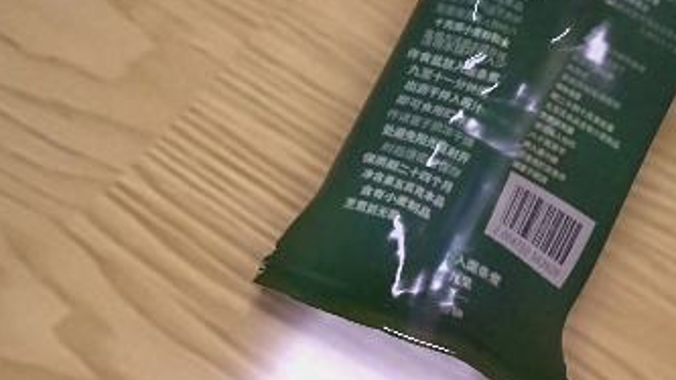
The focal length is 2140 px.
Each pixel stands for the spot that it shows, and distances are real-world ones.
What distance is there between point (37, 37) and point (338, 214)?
4.42 inches

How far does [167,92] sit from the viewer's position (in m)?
0.65

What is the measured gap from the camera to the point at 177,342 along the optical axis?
2.046ft

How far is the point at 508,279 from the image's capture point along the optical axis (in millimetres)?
618

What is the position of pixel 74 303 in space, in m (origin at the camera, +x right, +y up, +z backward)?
(-0.077, -0.033, -0.626)

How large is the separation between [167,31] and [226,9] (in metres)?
0.02

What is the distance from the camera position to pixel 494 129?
634 millimetres

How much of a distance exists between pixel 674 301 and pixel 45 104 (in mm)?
198

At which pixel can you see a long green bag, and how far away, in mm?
[607, 13], 651 mm

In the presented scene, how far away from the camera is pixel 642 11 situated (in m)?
0.65

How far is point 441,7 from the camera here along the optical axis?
0.65 meters

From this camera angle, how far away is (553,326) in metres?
0.62

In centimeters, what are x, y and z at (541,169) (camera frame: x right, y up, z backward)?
(6.0, 0.6, -63.1)

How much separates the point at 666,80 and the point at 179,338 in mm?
166

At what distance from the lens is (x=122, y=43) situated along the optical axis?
0.66 metres
